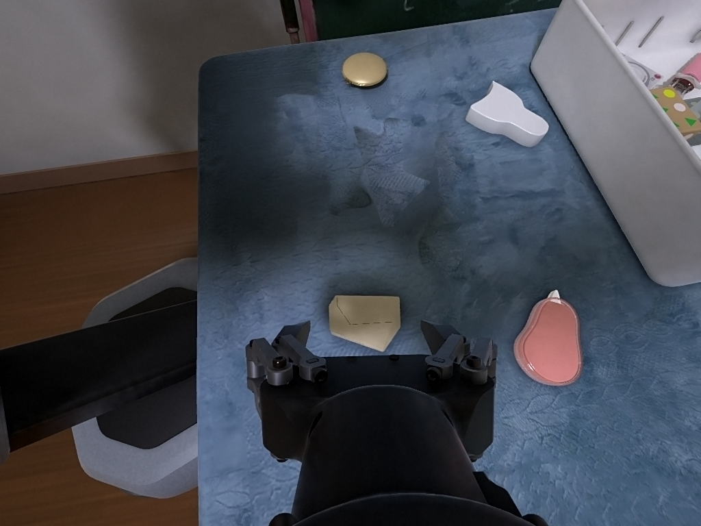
> Estimate the depth separation of the round case at (376, 68) relative to the pink correction tape at (554, 360). Use cm. A rough figure will do. Say it as you would aloud.
Twelve centimetres
> I'm wondering how far the surface at (455, 18) is from the round case at (376, 68). Use cm. A rough figure will do. Say it as you would aloud.
Thirty-three centimetres
> Which is closest to the camera between the surface at (455, 18) and the surface at (274, 142)?
The surface at (274, 142)
> Which sits further from the lens, the surface at (458, 310) or the surface at (404, 425)?
The surface at (458, 310)
> delta depth the surface at (265, 85) vs the surface at (584, 143), in cm? A rough figure will do. Say it as you would aloud.
Six centimetres
